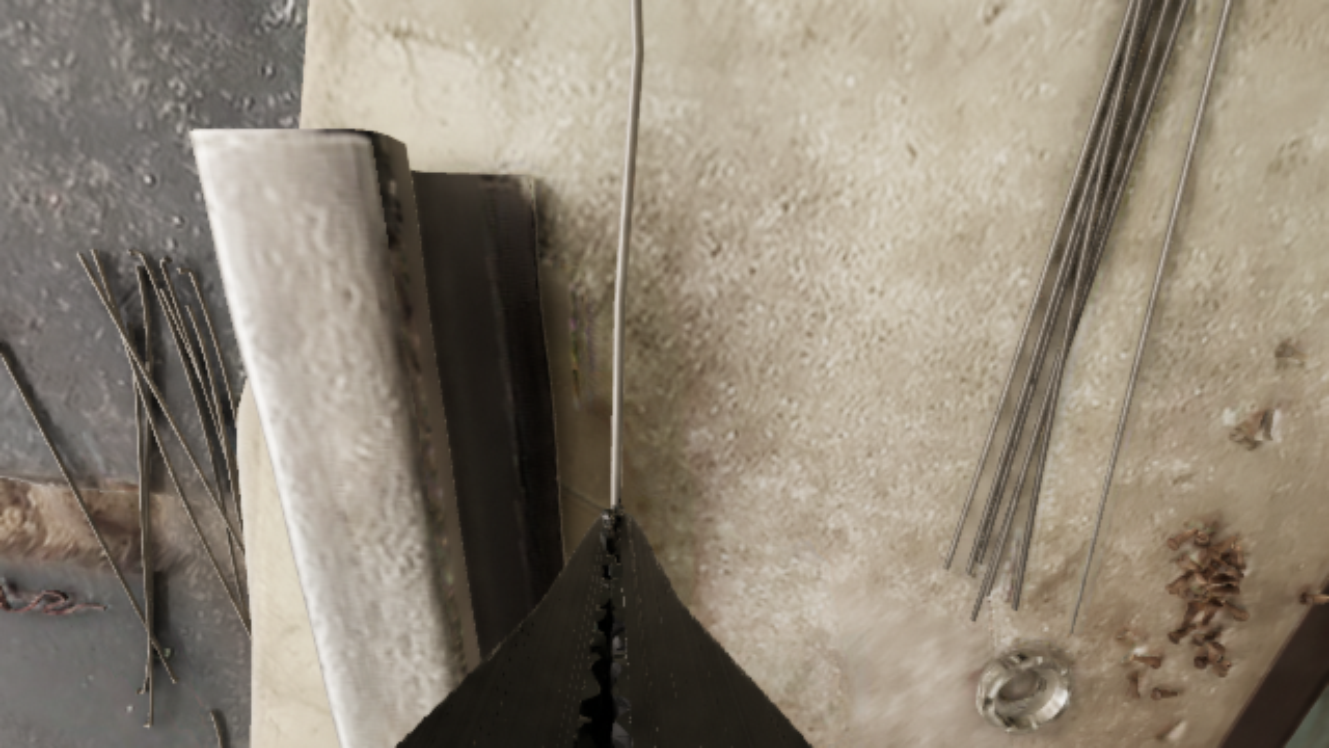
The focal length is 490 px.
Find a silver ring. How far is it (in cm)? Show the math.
Pixel: (1008, 715)
Edge pixels: (978, 711), (1071, 669)
Span in pixels = sqrt((1071 - 978)**2 + (711 - 669)**2) = 102 px
True span ~ 4.0 cm
Distance from the camera = focal length * true span / span in pixels = 490 * 4.0 / 102 = 19.2 cm
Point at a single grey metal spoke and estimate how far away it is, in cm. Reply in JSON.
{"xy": [634, 127], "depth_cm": 8.0}
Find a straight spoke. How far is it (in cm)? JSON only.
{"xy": [1022, 557], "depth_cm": 18.4}
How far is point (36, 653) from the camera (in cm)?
29.8
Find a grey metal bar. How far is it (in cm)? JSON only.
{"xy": [428, 460], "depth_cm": 11.1}
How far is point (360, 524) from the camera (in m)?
0.111
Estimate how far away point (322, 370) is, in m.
0.101
